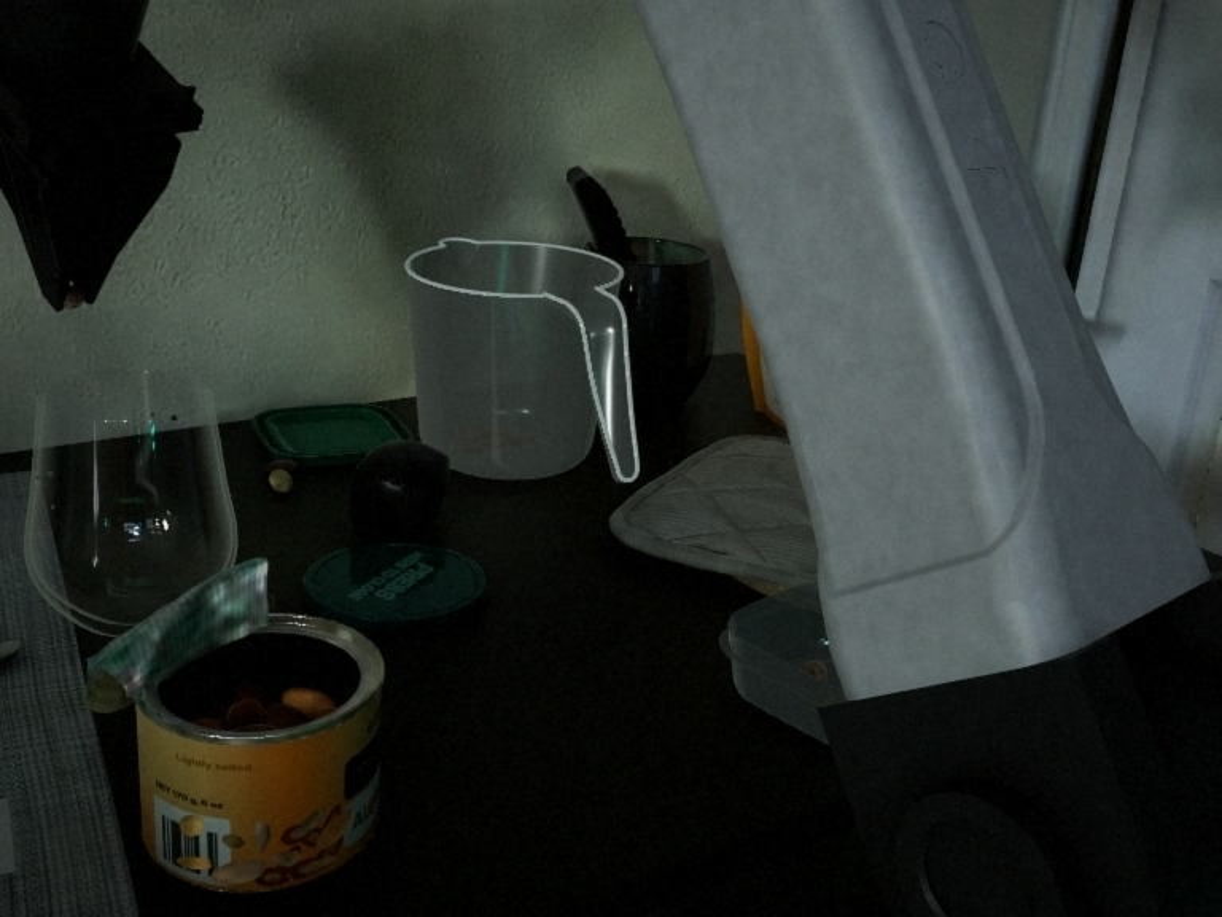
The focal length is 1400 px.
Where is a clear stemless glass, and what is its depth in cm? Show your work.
Position in the image: (108, 492)
Endpoints: (28, 502), (231, 502)
Apparent size = 231 − 28 = 203 px
Actual size ≈ 8.3 cm
Depth = focal length × actual size / apparent size = 1400 × 8.3 / 203 = 57.2 cm
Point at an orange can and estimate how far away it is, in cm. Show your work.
Position in the image: (264, 782)
Endpoints: (197, 585), (314, 885)
Apparent size = √((314 − 197)² + (885 − 585)²) = 322 px
Actual size ≈ 11.2 cm
Depth = focal length × actual size / apparent size = 1400 × 11.2 / 322 = 48.7 cm
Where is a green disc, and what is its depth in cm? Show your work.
Position in the image: (377, 581)
Endpoints: (304, 586), (486, 586)
Apparent size = 486 − 304 = 182 px
Actual size ≈ 8.7 cm
Depth = focal length × actual size / apparent size = 1400 × 8.7 / 182 = 66.9 cm
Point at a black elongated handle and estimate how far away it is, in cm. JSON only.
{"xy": [603, 242], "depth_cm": 92.4}
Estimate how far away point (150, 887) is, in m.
0.469
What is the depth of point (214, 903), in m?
0.464
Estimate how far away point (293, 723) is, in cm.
49.5
